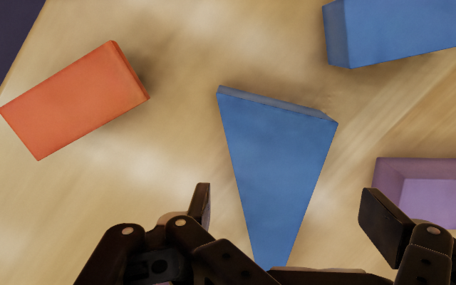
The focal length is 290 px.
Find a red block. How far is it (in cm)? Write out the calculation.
Position in the image: (35, 114)
Edges: (55, 73), (91, 131)
Span in the image = sqrt((91 - 55)^2 + (131 - 73)^2) = 68 px
Actual span: about 3.6 cm
Distance from the camera = focal length * actual span / span in the image = 290 * 3.6 / 68 = 15.4 cm
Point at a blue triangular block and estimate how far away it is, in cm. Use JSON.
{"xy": [295, 143], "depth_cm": 17.5}
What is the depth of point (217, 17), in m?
0.189
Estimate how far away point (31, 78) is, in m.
0.202
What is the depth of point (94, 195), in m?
0.229
